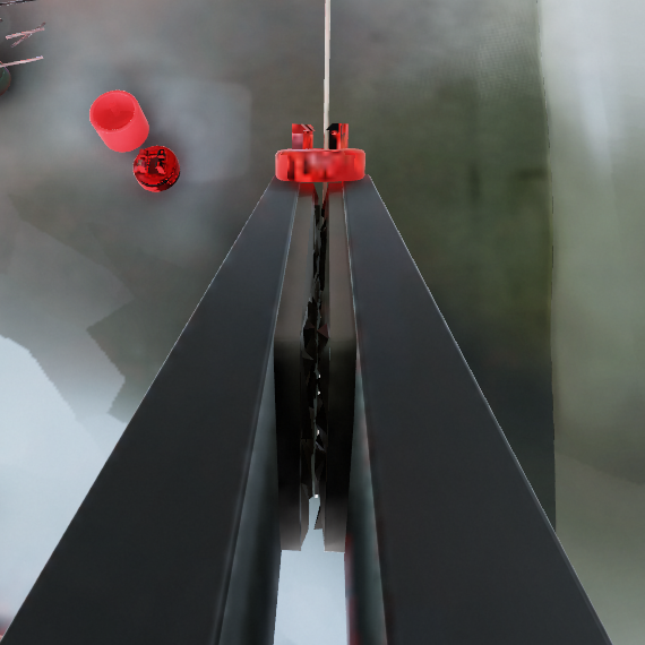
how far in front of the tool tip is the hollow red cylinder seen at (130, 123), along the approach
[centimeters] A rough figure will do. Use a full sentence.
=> The forward distance from the fingertips along the approach axis to the hollow red cylinder seen at (130, 123) is 7 centimetres.
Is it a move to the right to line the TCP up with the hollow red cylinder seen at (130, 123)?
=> No.
